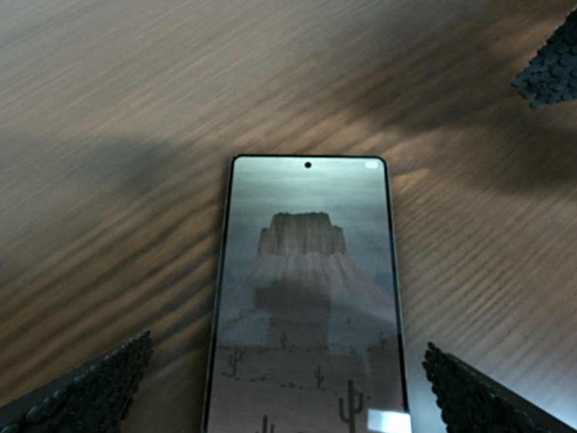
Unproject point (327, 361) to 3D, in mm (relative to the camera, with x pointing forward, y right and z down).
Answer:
(95, 15, 57)

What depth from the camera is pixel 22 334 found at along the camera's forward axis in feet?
0.35

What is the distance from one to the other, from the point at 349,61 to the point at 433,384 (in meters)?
0.17

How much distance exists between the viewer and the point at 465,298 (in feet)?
0.36

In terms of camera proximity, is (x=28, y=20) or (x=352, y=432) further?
(x=28, y=20)

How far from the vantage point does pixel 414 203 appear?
0.407 ft

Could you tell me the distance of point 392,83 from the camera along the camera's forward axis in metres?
0.15

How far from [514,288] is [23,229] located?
0.779 ft

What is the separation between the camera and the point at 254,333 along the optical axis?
99 millimetres

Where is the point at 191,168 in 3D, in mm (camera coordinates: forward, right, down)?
(133, -52, -25)

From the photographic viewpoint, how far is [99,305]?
0.11 metres

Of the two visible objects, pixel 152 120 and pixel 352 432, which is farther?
pixel 152 120

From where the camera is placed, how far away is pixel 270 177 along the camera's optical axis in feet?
0.39

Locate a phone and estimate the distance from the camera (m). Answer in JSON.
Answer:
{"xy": [310, 324], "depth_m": 0.100}

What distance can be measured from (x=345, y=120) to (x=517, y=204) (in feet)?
0.31

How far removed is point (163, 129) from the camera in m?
0.14

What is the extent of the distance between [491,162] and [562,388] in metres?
0.10

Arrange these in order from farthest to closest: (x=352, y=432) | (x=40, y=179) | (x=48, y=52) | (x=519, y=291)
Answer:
(x=48, y=52) → (x=40, y=179) → (x=519, y=291) → (x=352, y=432)
